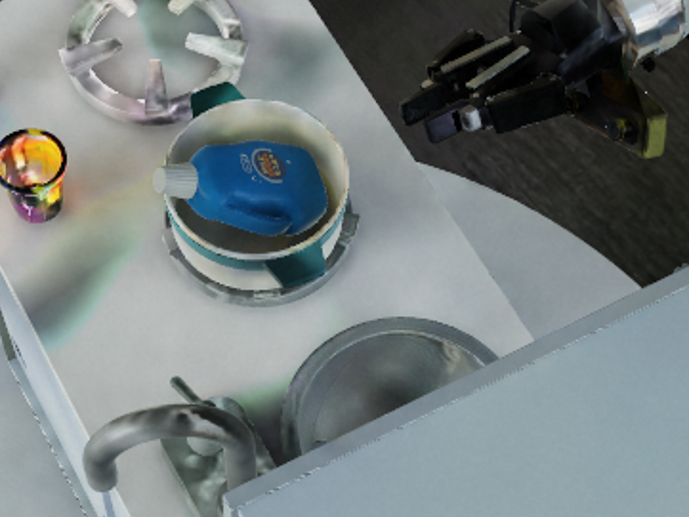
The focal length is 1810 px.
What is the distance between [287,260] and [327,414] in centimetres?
13.4

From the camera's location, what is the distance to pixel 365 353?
1256 millimetres

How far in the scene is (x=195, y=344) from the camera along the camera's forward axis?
1.237 meters

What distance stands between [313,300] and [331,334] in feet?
0.095

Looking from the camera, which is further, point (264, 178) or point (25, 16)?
point (25, 16)

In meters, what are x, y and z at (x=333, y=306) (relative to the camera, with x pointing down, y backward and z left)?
(0.033, -1.254, 0.008)

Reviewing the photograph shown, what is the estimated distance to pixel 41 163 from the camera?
127.6 cm

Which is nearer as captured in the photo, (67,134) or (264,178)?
(264,178)

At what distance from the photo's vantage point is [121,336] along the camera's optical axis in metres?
1.238

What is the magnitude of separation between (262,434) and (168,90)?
28.4 cm

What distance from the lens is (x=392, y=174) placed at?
4.289 feet

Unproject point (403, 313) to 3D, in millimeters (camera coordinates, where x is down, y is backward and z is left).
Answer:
(38, -1253, -41)

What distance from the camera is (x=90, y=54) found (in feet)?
4.330

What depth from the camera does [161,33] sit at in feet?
4.470

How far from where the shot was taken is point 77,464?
1.529 metres

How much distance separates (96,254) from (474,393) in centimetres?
51.8

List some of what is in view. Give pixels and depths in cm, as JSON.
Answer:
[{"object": "multicoloured cup", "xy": [33, 174], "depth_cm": 128.7}]

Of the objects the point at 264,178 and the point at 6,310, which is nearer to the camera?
the point at 264,178
